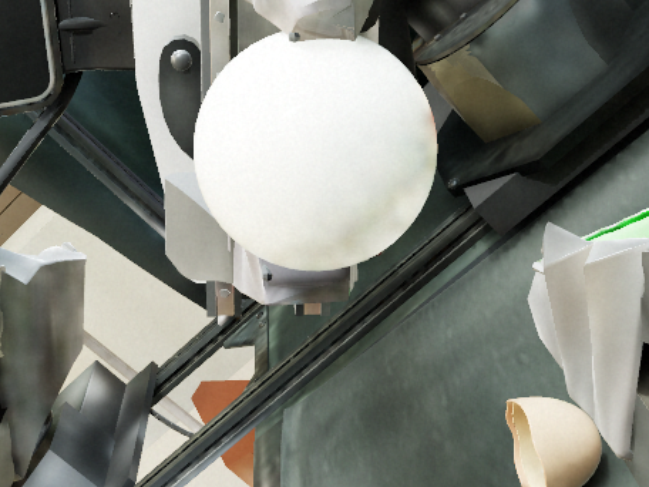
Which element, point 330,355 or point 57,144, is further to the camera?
point 57,144

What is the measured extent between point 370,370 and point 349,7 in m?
0.510

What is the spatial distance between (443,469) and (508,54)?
255mm

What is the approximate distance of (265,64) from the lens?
13.6cm

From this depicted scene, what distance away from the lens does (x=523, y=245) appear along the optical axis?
0.602 m

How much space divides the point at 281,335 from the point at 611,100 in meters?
0.349

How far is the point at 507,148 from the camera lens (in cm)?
61.2

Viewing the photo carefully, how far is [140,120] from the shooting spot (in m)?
0.791

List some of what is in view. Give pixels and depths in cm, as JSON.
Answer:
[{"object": "white domed toy", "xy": [269, 147], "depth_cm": 13.2}, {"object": "brown rounded toy", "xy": [551, 430], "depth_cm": 40.6}]

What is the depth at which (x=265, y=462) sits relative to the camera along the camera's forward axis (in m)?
0.653

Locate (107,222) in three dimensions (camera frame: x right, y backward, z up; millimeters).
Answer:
(-202, -852, 19)

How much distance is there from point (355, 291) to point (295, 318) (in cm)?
7.4

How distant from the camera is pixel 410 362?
60.3cm

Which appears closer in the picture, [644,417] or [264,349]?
[644,417]

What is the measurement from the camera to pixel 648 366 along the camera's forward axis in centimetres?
10.3

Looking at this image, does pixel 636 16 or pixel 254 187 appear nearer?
pixel 254 187

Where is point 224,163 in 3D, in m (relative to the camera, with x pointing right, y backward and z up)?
(-0.015, -0.136, 0.012)

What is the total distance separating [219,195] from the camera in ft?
0.459
